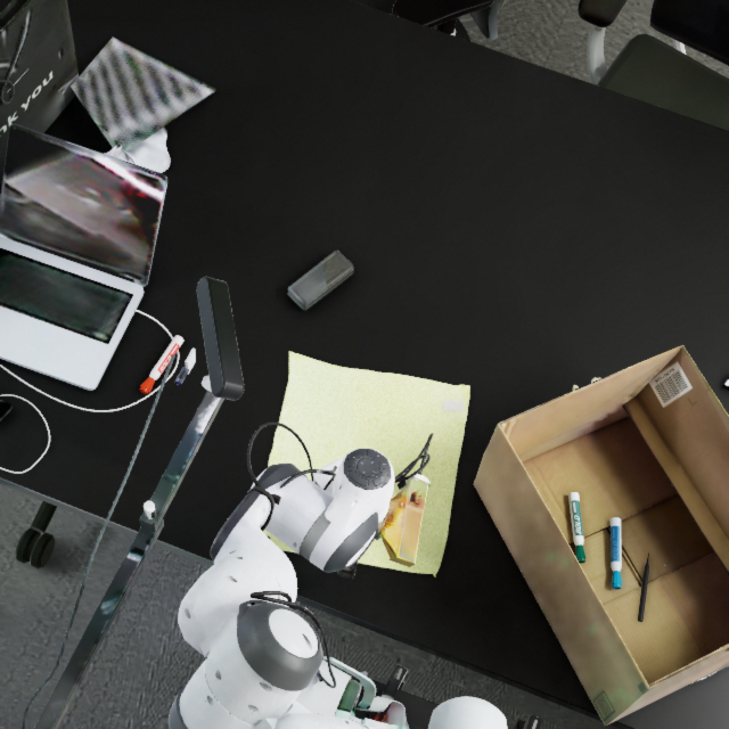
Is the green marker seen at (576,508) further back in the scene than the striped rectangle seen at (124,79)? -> no
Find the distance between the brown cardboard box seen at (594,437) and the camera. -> about 239 cm
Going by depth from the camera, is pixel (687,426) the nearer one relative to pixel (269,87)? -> yes
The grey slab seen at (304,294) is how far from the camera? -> about 245 cm
